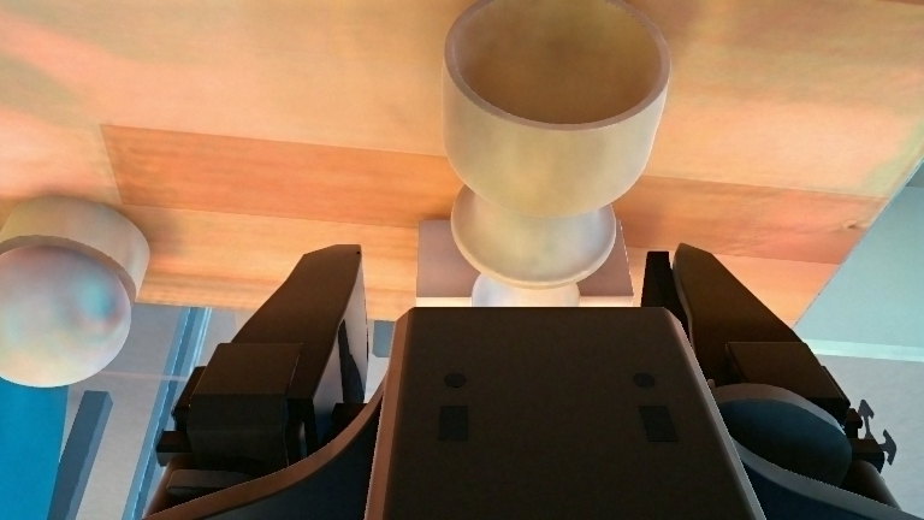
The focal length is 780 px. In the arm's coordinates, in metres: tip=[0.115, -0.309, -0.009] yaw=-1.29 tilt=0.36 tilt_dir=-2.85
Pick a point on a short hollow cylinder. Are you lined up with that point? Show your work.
Short hollow cylinder: pixel (101, 241)
Where the gripper would land: (496, 199)
Error right in the picture: about -0.109 m
Error up in the picture: about -0.049 m
Picture right, in the arm's axes = (cos(yaw), sin(yaw)) = (cos(-1.29), sin(-1.29)) = (0.277, -0.961)
Picture up, in the arm's axes = (-sin(yaw), cos(yaw)) = (0.961, 0.277)
Move = error right * picture right + error up * picture up = -0.109 * (0.277, -0.961) + (-0.049) * (0.961, 0.277) = (-0.077, 0.091) m
Target = tip + move = (0.115, -0.309) + (-0.077, 0.091) = (0.038, -0.218) m
Distance to move = sqrt((-0.077)^2 + 0.091^2) = 0.119 m
Lined up (within 0.02 m)? 0.119 >= 0.02, so no
